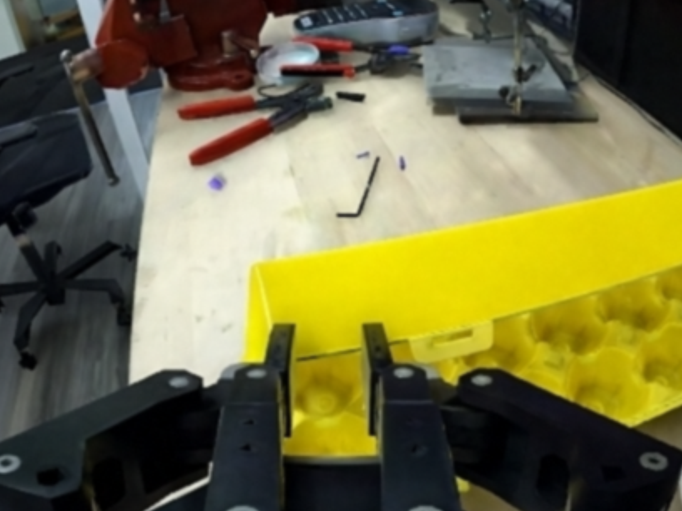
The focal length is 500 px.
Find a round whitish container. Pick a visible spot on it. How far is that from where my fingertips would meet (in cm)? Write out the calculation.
Where the fingertips would meet: at (328, 351), depth ~ 16.1 cm
Round whitish container: at (274, 60), depth ~ 63.1 cm
Ahead = object depth - fingertip depth = 63.1 - 16.1 = 47.0 cm
Right of the fingertips ~ -6.6 cm
Down from the fingertips ~ -22.2 cm
Straight-line distance = sqrt(ahead**2 + right**2 + down**2) = sqrt(47.0**2 + (-6.6)**2 + (-22.2)**2) = 52.4 cm
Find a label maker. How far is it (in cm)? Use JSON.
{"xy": [366, 17], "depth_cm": 63.8}
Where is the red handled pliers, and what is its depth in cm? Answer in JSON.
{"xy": [264, 129], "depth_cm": 49.2}
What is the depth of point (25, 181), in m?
1.273
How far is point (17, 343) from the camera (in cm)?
130.7
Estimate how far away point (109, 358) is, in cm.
138.1
